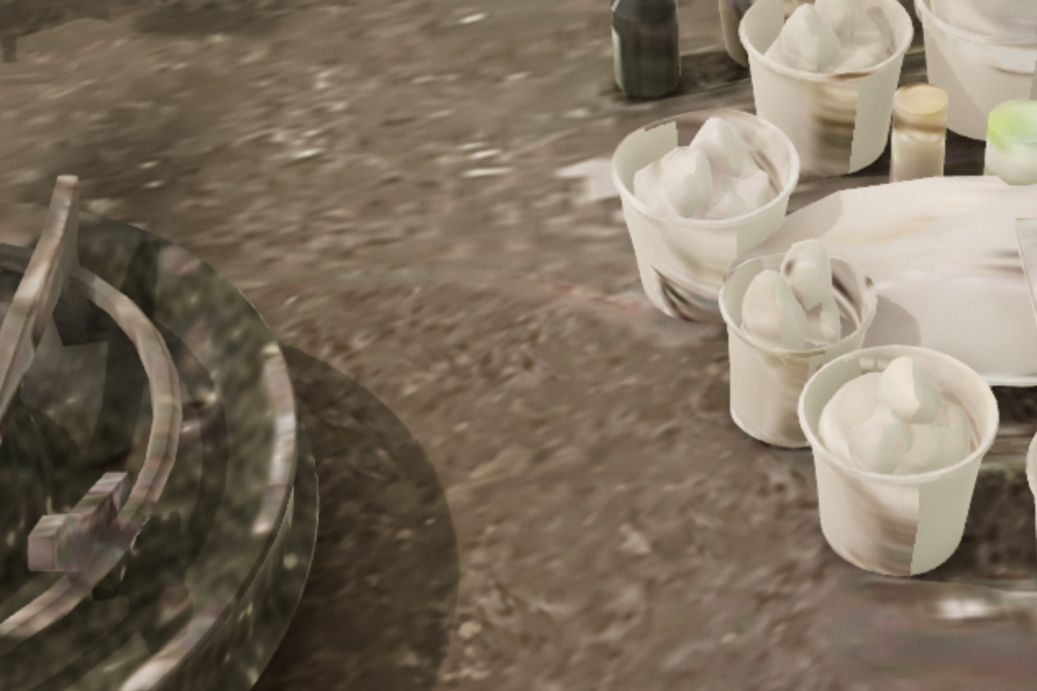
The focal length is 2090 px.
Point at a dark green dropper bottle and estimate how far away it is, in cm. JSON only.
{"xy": [642, 54], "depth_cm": 76.1}
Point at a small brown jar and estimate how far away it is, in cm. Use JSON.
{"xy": [914, 137], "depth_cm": 69.7}
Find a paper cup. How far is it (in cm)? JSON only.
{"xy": [781, 332], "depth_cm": 59.9}
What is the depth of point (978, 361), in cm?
62.0
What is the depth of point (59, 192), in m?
0.617
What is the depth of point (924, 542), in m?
0.583
